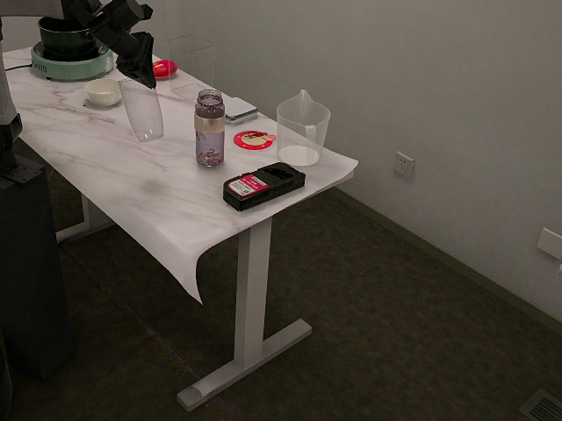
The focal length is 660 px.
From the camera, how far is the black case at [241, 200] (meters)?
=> About 1.60 metres.
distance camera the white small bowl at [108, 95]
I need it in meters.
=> About 2.02 metres.
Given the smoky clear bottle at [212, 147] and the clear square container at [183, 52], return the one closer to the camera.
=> The smoky clear bottle.
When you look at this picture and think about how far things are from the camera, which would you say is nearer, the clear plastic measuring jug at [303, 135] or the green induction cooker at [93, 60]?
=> The clear plastic measuring jug.
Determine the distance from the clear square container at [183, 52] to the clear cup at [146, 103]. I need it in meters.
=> About 0.48 metres.
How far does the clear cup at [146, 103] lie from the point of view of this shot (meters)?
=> About 1.60 metres.
